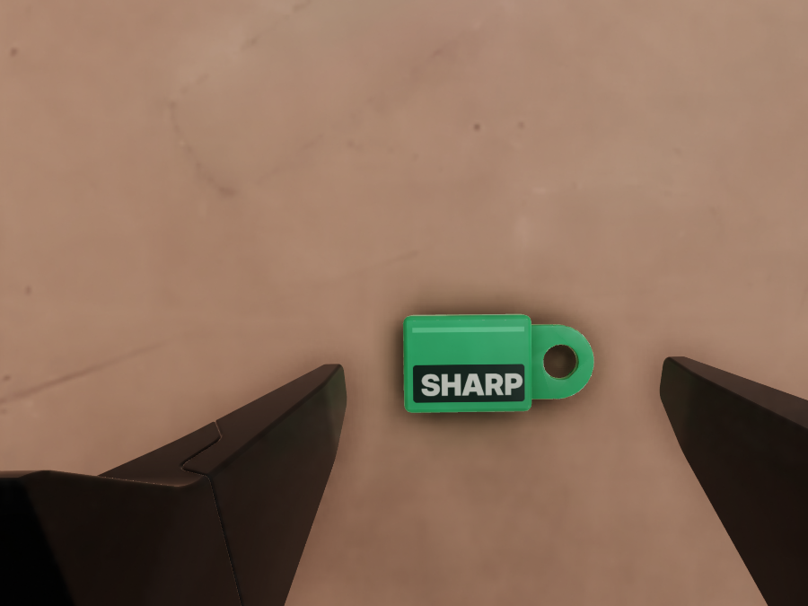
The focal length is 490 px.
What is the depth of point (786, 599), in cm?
7.7
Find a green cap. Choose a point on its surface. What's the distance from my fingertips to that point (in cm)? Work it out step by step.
Where the fingertips would meet: pixel (503, 382), depth ≈ 11.4 cm
Green cap: pixel (459, 357), depth ≈ 12.8 cm
Ahead = object depth - fingertip depth = 12.8 - 11.4 = 1.4 cm
Right of the fingertips ≈ -1.0 cm
Down from the fingertips ≈ -0.4 cm
Distance = sqrt(ahead^2 + right^2 + down^2) = sqrt(1.4^2 + (-1.0)^2 + (-0.4)^2) = 1.8 cm
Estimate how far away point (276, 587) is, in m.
0.080
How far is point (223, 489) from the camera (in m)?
0.065
